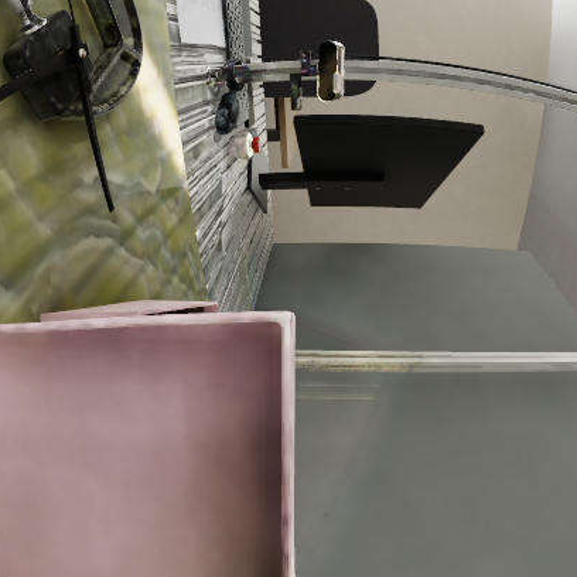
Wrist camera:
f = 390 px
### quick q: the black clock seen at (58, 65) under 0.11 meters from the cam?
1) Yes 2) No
2

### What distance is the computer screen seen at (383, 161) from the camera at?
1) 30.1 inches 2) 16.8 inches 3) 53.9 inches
1

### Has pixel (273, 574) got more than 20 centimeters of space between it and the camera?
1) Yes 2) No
2

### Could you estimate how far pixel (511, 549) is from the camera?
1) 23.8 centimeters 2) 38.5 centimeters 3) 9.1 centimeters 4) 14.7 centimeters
2

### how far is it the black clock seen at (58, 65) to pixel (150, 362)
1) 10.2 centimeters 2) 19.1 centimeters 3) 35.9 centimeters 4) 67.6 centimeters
2

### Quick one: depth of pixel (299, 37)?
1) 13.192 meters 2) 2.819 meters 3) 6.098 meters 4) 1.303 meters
4

